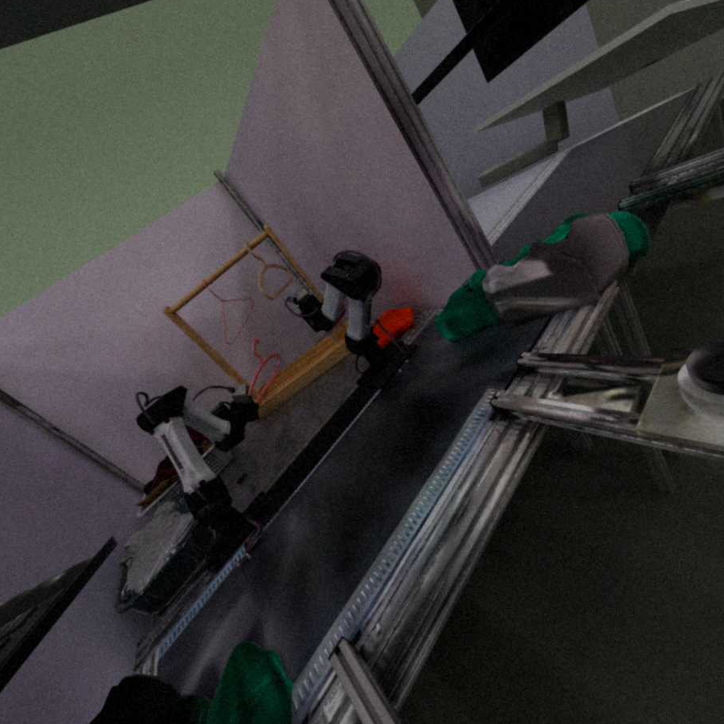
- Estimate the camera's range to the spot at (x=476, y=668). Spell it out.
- nine hundred seventy-three millimetres
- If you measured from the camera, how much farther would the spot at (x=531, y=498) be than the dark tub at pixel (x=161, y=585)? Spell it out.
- four hundred fifty-eight millimetres
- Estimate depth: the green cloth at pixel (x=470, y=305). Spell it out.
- eight hundred six millimetres
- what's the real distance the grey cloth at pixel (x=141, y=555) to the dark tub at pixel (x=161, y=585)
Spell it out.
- one hundred fifty-five millimetres
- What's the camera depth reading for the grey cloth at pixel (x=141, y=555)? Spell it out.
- eight hundred sixty-five millimetres
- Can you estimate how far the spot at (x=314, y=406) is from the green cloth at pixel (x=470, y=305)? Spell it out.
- six hundred thirty-six millimetres
